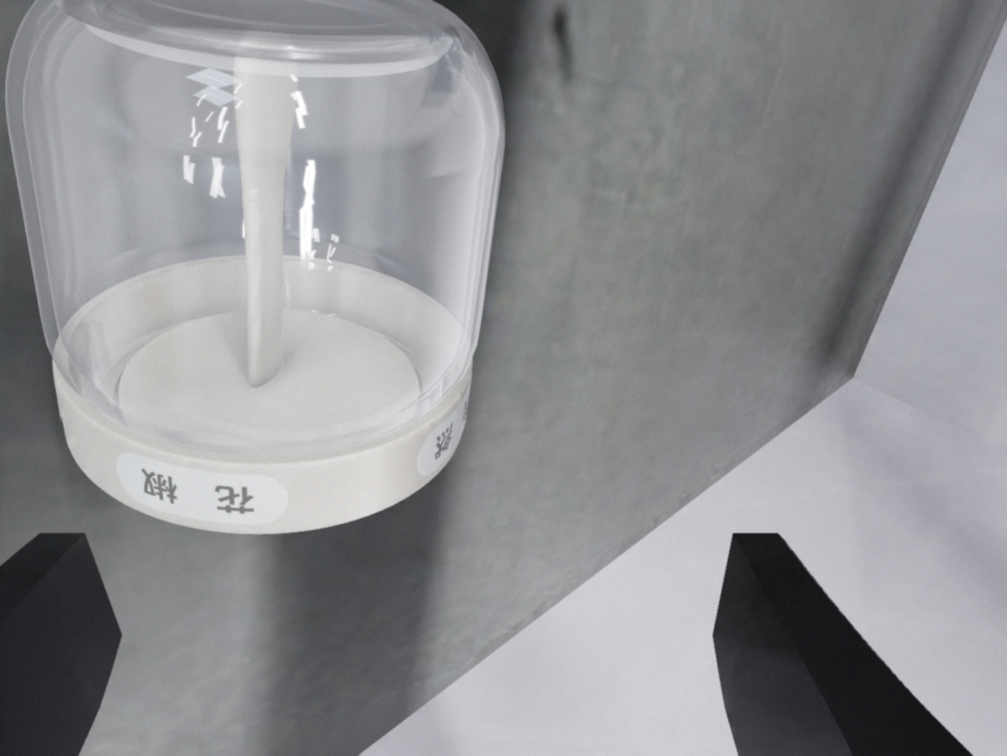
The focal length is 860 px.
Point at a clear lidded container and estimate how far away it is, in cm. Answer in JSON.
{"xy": [306, 194], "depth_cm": 11.6}
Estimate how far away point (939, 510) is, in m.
0.61
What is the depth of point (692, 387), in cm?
47.7
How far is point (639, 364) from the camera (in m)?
0.41
